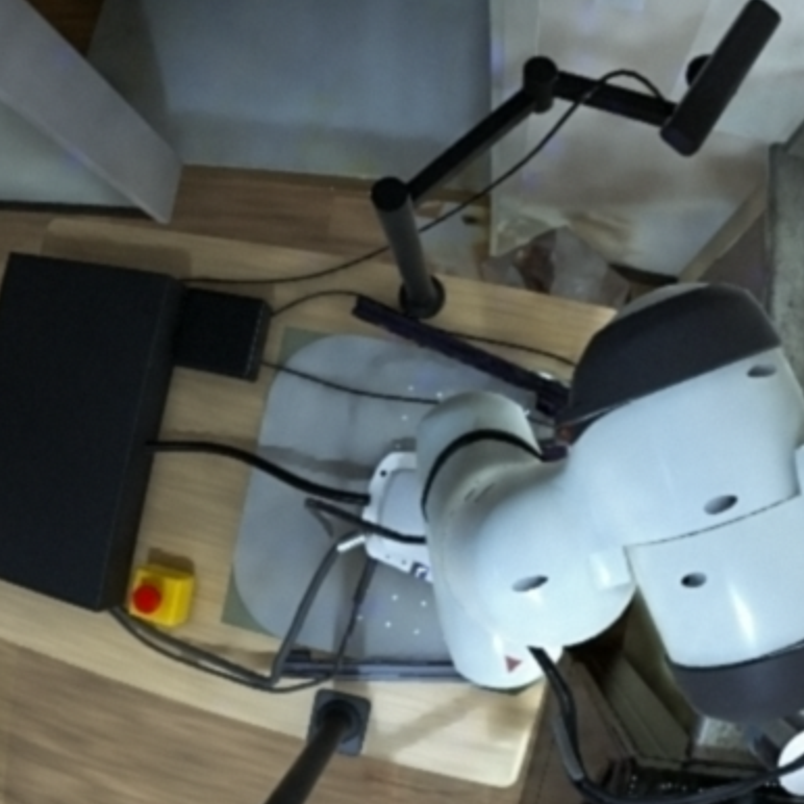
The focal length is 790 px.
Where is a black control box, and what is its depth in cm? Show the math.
Pixel: (48, 469)
Edge pixels: (30, 589), (98, 264)
Apparent span = √((98 − 30)² + (589 − 264)²) = 332 px
Actual span ≈ 47.5 cm
Distance = focal length × actual span / apparent span = 790 × 47.5 / 332 = 113.0 cm
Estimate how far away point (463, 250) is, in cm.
189.4
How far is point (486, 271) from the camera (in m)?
1.814
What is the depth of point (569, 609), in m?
0.369
